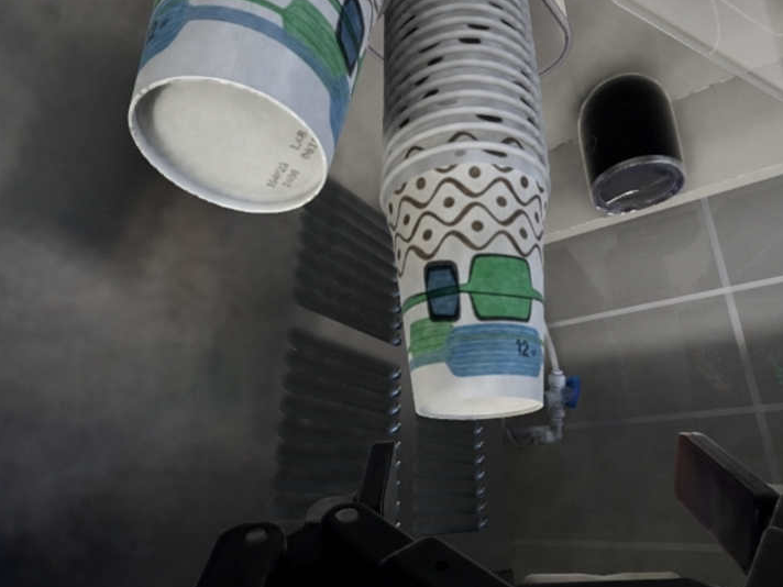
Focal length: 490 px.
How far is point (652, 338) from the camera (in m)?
0.46
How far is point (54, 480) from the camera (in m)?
0.15
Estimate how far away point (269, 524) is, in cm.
10.4
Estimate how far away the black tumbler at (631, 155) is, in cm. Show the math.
True span ≈ 12.6 cm
Endpoints: (615, 76), (643, 208)
Span in the image = sqrt((643 - 615)^2 + (208 - 76)^2) = 135 px
Distance = focal length * true span / span in the image = 490 * 12.6 / 135 = 45.7 cm
